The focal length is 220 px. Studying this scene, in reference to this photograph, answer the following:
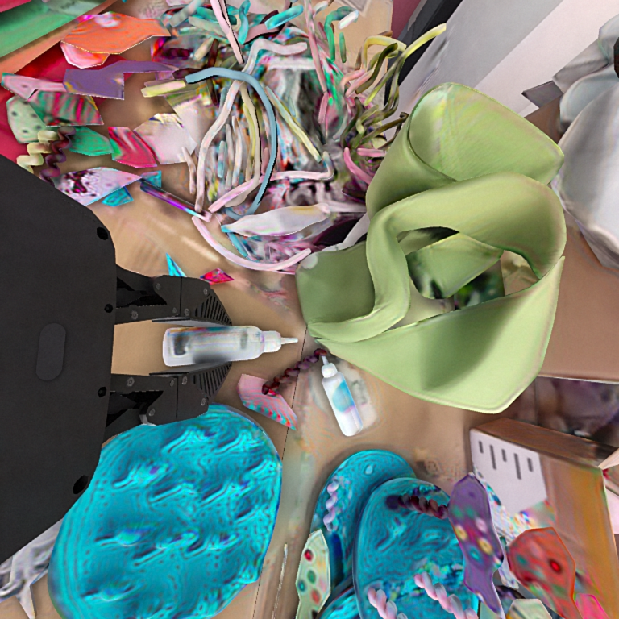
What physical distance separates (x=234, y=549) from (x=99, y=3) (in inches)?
18.82

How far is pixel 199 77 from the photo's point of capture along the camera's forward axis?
0.21 meters

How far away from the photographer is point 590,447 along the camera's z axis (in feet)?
0.85

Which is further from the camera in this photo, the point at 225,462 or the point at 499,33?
the point at 499,33

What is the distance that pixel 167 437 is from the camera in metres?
0.16

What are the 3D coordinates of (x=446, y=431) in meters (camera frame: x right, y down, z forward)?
(0.191, 0.170, 0.311)

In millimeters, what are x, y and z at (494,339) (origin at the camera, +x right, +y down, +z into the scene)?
(117, 19, 142)

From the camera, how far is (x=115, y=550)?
0.477 ft

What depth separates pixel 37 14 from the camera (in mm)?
183

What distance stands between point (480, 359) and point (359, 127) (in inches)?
9.73

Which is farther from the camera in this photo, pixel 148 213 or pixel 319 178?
pixel 319 178

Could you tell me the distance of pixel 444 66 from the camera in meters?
0.88

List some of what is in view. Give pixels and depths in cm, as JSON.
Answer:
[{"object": "small white glue bottle", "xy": [333, 385], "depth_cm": 22.8}, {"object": "turquoise decorated fish craft", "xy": [432, 555], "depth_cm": 22.4}, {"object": "pink angular scrap", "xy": [272, 410], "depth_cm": 22.0}, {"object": "dark purple spiral", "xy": [49, 159], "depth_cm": 17.0}]

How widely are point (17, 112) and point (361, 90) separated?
0.30 meters

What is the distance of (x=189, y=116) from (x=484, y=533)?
17.42 inches

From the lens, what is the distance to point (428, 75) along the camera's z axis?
3.182ft

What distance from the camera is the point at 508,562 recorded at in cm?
18.4

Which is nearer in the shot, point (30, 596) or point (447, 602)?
point (30, 596)
